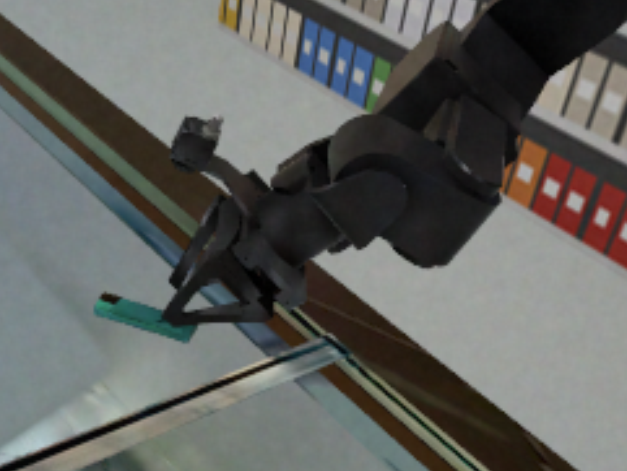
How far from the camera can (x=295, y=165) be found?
0.66m

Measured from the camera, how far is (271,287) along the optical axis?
2.221 ft

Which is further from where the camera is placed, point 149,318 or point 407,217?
point 149,318

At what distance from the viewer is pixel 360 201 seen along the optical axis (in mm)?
631

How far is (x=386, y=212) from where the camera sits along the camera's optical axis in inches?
25.03

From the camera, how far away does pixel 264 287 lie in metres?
0.68

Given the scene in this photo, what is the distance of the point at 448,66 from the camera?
77.7cm

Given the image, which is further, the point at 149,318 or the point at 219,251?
the point at 149,318

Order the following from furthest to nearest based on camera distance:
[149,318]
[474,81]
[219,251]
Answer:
1. [474,81]
2. [149,318]
3. [219,251]

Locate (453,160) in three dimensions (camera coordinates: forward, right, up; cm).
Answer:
(64.8, 9.1, 4.9)

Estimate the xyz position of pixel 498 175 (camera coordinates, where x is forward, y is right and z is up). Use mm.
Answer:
(666, 122, 39)

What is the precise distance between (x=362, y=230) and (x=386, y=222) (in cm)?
1.6

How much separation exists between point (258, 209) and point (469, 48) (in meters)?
0.30

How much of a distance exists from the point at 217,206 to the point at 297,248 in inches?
3.08

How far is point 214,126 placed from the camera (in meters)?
0.63

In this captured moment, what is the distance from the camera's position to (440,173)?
644 mm

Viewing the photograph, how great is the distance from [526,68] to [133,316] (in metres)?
0.42
